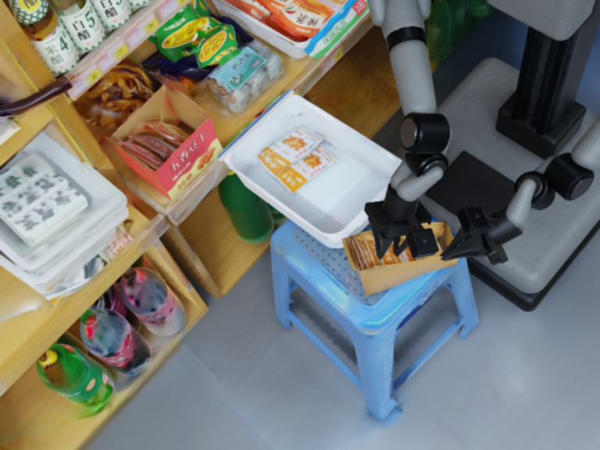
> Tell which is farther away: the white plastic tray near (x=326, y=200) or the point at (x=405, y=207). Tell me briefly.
Probably the white plastic tray near (x=326, y=200).
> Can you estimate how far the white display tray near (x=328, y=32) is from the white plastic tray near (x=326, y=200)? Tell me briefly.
About 0.36 m apart.
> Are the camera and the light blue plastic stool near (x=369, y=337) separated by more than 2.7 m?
no
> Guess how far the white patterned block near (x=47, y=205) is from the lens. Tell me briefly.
It's roughly 1.44 m from the lens.
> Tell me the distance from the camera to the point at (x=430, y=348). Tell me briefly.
The camera is 1.71 m from the point at (x=430, y=348).
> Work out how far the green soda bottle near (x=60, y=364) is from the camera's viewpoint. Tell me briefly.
Around 1.62 m.
